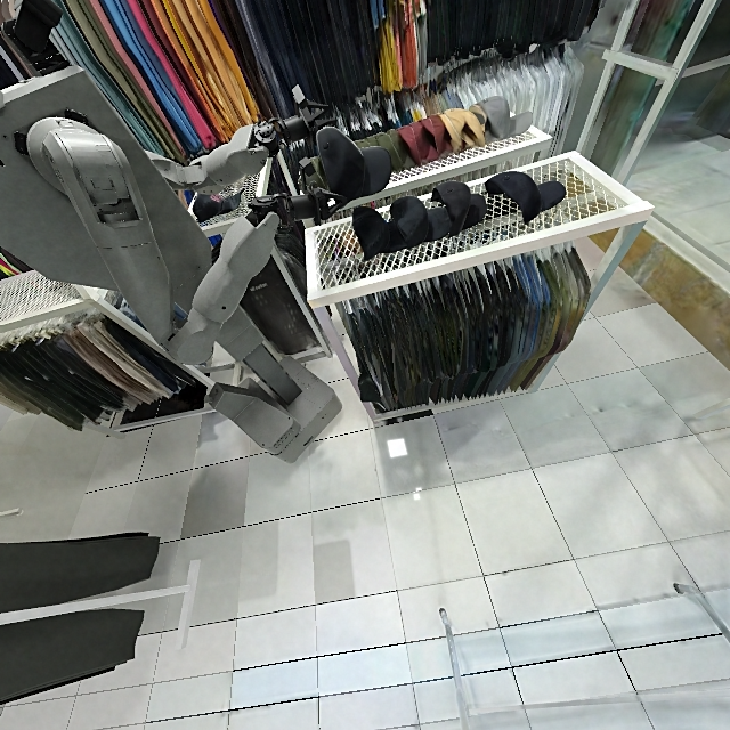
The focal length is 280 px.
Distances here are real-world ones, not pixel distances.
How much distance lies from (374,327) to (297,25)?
173.1cm

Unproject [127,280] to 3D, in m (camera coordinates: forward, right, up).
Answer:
(0.656, -0.552, 0.197)

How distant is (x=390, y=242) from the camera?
92.1cm

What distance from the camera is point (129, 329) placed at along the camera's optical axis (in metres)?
1.263

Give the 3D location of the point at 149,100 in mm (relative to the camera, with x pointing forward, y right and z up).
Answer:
(1611, -1225, 1505)

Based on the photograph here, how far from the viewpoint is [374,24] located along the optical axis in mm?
1521

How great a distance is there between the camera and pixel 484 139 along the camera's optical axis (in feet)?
3.705

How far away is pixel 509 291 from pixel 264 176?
130.4cm

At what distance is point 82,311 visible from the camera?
1306 millimetres

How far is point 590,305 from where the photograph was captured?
42.26 inches

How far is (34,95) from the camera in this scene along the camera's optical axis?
1.844 ft

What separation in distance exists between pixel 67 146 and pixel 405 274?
2.456ft

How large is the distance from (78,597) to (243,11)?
2659 mm

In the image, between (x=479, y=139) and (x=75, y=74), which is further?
(x=479, y=139)

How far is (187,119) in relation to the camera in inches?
66.78

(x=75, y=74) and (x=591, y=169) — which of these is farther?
(x=591, y=169)
